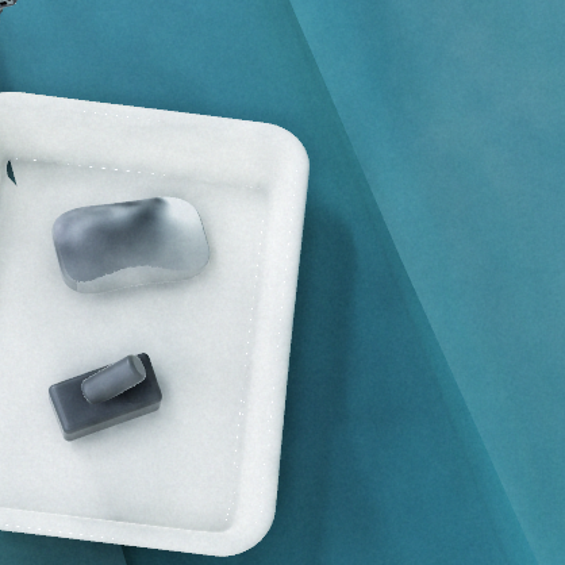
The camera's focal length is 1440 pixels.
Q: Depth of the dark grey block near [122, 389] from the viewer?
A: 85.9cm.
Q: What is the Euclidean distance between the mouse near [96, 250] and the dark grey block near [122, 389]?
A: 9.4cm.
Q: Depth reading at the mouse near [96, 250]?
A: 89.6cm.
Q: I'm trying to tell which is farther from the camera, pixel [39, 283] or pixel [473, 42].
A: Pixel [39, 283].
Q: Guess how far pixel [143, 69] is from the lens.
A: 100.5cm.
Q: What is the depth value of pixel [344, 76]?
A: 98.2cm.
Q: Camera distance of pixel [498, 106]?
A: 77.6cm.
